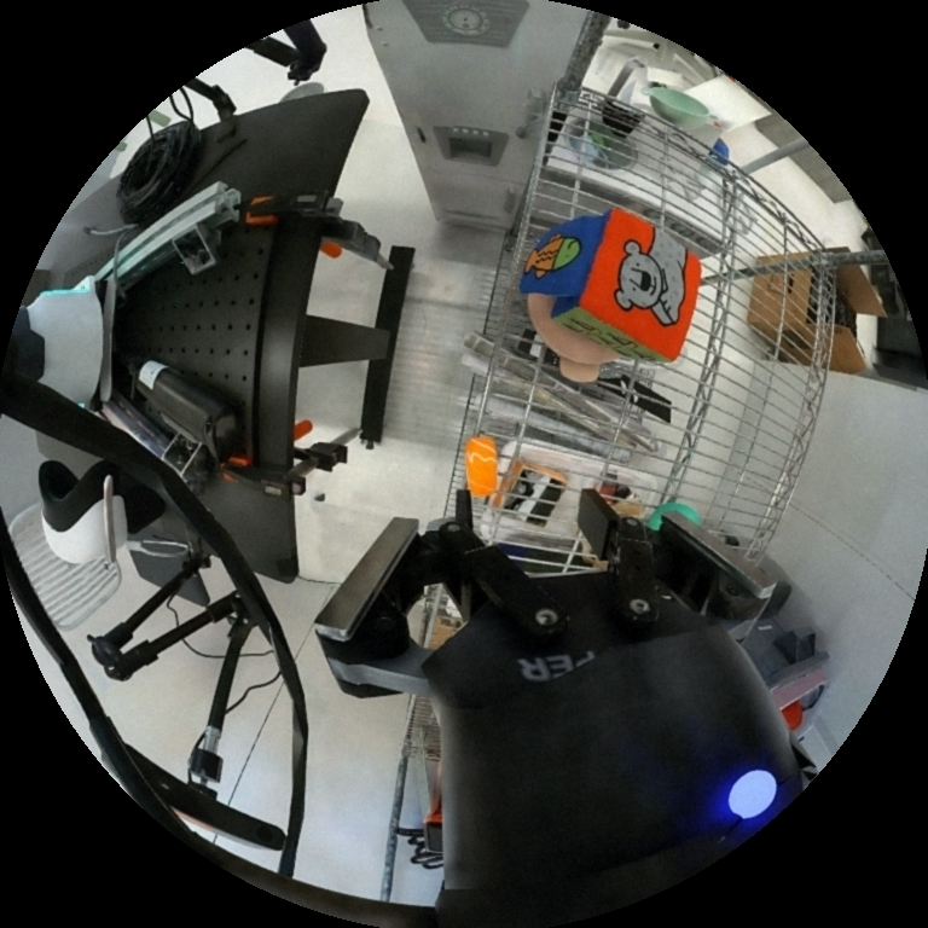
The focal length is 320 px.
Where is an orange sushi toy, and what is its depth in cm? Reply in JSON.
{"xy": [477, 470], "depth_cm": 30.7}
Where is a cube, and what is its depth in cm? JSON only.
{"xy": [620, 254], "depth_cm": 14.9}
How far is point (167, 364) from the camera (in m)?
0.255
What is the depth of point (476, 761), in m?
0.035
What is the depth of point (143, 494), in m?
0.278
